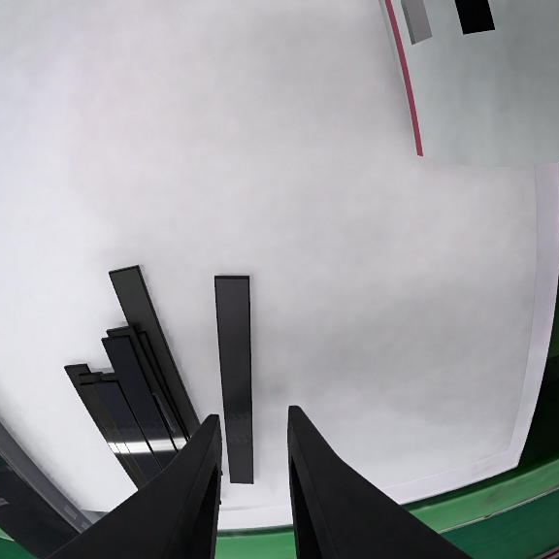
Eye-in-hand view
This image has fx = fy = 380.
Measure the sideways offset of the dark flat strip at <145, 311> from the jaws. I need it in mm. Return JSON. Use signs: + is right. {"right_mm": -30}
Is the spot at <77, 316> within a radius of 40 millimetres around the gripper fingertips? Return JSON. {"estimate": false}
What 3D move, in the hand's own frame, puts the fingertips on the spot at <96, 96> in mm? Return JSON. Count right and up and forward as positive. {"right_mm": -38, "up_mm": 93, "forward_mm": 7}
